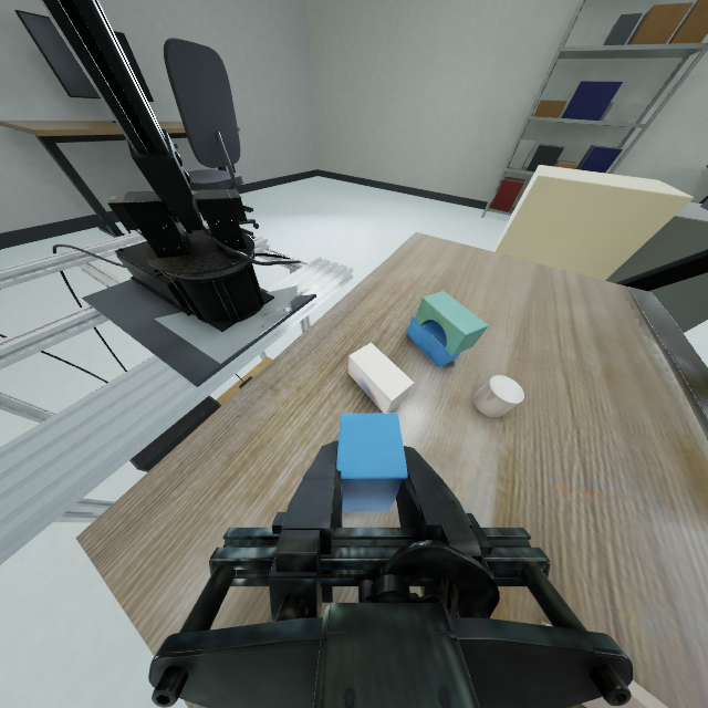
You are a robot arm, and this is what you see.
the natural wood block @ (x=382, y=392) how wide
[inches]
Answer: 1.6 inches
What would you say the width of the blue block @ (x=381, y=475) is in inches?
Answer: The blue block @ (x=381, y=475): about 1.1 inches.
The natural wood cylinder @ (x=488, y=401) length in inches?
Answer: My estimate is 1.6 inches.
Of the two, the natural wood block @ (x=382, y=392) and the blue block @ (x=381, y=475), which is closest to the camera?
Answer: Looks like the blue block.
